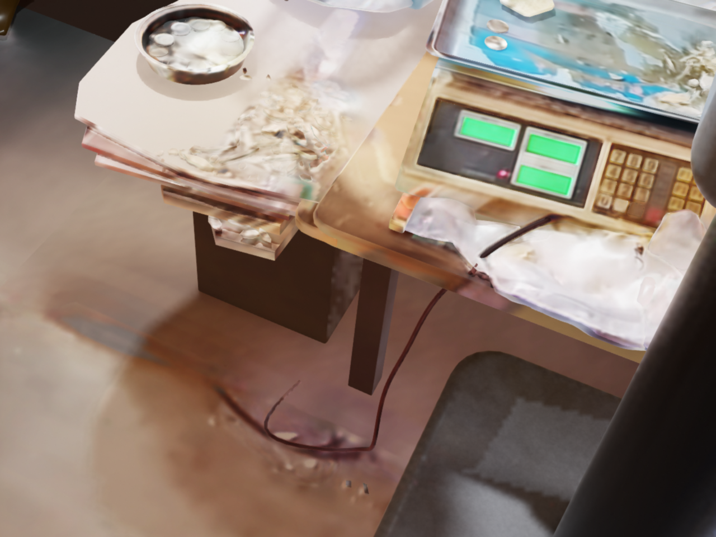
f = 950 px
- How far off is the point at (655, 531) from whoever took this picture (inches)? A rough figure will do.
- around 32 in
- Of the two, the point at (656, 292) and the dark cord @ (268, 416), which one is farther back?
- the dark cord @ (268, 416)
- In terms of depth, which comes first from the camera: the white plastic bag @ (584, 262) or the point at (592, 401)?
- the white plastic bag @ (584, 262)
